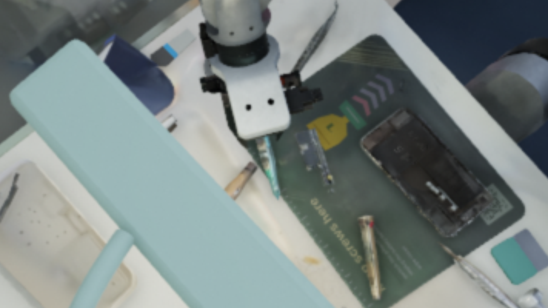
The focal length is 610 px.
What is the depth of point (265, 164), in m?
0.671
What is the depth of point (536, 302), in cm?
60.3
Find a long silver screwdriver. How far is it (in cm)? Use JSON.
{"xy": [484, 282], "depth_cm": 62.1}
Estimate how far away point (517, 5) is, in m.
1.002
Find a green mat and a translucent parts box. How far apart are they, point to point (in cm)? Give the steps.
Green mat: pixel (414, 256), depth ≈ 64.6 cm
Translucent parts box: pixel (54, 257), depth ≈ 65.5 cm
Gap in the image plane ≈ 38.5 cm
Depth gap = 65.5 - 64.6 = 0.9 cm
Straight-line distance = √(gap in the image plane² + depth gap²) = √(38.5² + 0.9²) = 38.5 cm
